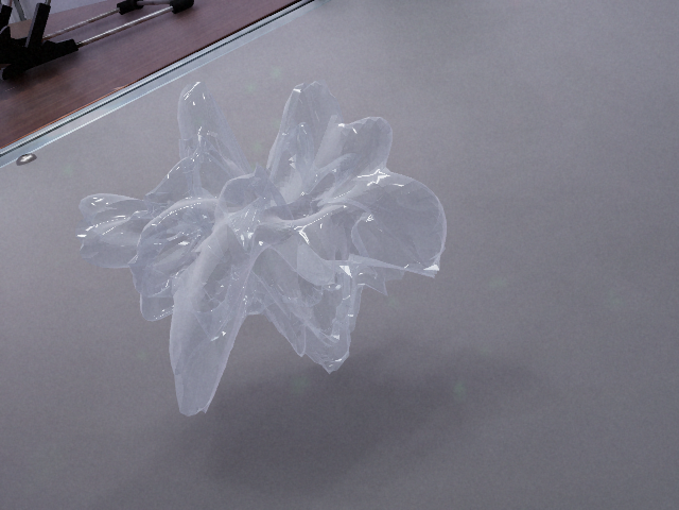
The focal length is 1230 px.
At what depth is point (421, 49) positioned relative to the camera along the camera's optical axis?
56.3cm

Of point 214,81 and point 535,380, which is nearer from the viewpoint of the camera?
point 535,380

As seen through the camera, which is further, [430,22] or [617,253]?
[430,22]

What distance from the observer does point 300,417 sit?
0.254 meters

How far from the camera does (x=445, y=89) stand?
0.478 m

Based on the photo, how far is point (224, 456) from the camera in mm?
248

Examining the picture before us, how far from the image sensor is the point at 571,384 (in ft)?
0.763

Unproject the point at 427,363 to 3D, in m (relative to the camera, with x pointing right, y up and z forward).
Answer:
(0.018, -0.023, 0.259)

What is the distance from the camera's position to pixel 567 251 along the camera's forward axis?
0.960 ft

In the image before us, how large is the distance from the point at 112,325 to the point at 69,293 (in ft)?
0.149

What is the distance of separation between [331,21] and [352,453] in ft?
1.676

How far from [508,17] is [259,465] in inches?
14.77

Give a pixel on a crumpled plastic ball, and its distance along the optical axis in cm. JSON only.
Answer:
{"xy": [177, 257], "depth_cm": 23.9}

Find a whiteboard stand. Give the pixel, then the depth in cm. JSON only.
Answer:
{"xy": [22, 52], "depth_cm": 95.1}

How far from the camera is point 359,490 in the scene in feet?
0.723

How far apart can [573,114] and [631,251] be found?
0.123m

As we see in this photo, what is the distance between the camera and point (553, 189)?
0.335 metres

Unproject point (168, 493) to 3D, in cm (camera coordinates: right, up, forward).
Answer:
(-3.4, -4.7, 24.1)

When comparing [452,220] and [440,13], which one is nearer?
[452,220]
